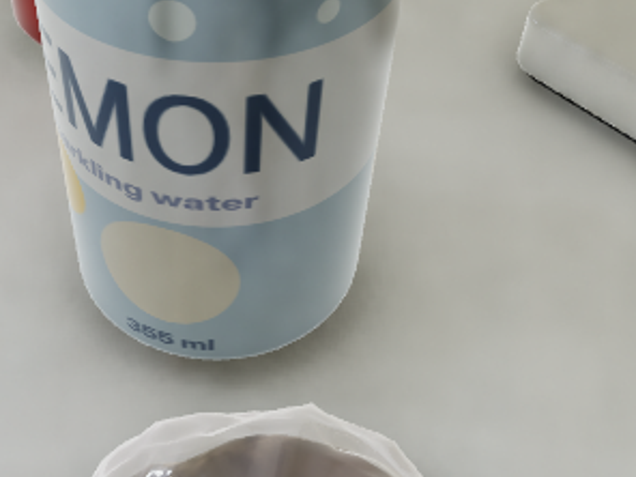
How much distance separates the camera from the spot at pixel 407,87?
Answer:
10.6 inches
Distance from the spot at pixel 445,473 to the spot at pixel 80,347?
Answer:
3.3 inches
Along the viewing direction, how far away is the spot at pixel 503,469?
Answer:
7.4 inches
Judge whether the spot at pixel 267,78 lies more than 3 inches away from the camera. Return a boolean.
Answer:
True
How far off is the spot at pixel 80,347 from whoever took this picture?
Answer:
7.8 inches
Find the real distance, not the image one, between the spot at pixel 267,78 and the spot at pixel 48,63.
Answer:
1.7 inches
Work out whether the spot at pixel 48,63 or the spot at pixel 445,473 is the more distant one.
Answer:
The spot at pixel 445,473
